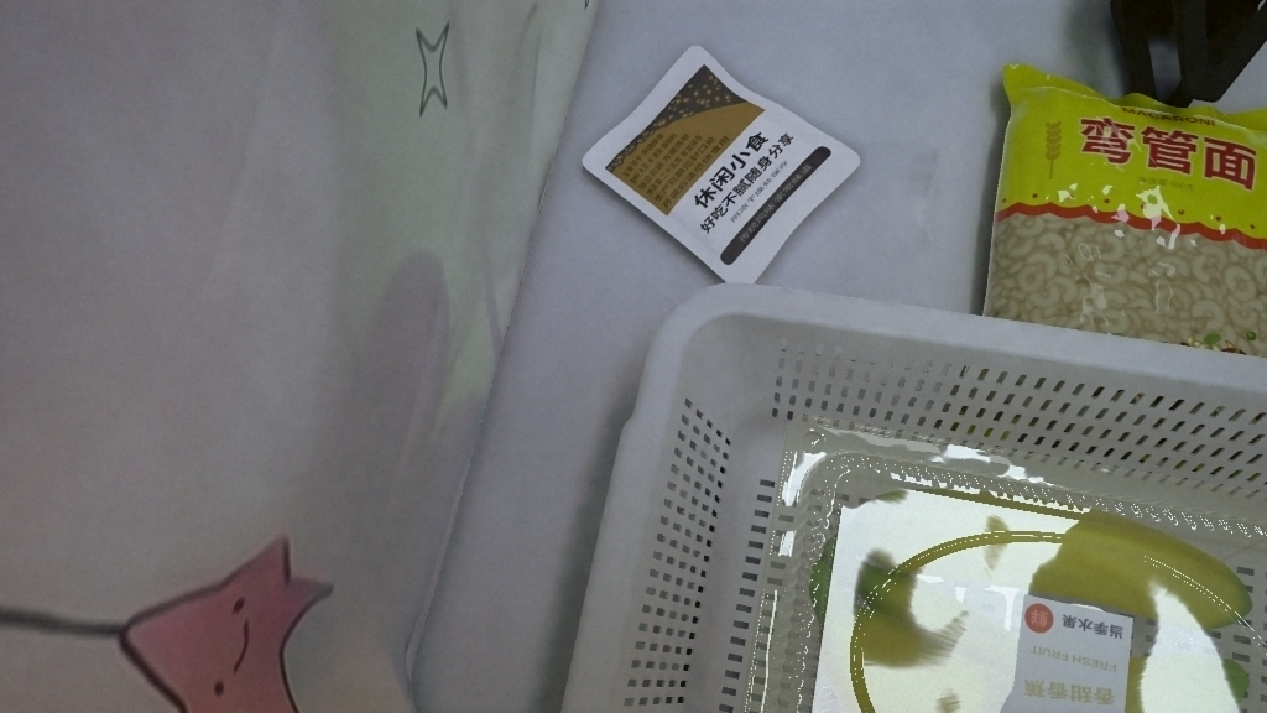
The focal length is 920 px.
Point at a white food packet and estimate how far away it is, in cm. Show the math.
Location: (674, 171)
Edges: (644, 99), (799, 223)
Span in the image = sqrt((799 - 644)^2 + (223 - 99)^2) = 198 px
Actual span: about 11.5 cm
Distance from the camera = focal length * actual span / span in the image = 920 * 11.5 / 198 = 53.4 cm
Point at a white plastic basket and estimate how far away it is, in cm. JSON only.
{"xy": [699, 349], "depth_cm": 38.9}
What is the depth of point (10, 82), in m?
0.145
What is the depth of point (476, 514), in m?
0.477
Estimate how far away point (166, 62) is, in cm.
17.6
